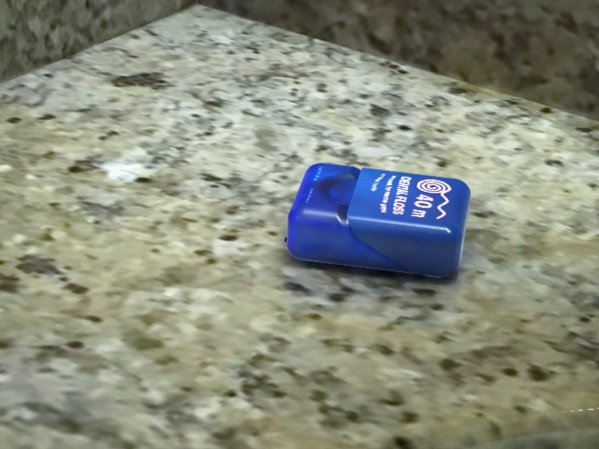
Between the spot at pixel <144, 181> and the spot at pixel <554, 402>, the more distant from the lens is the spot at pixel <144, 181>.
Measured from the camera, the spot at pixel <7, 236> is 0.486 metres away.
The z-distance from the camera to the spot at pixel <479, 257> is 0.486 metres.
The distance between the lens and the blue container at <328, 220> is 0.469 metres.
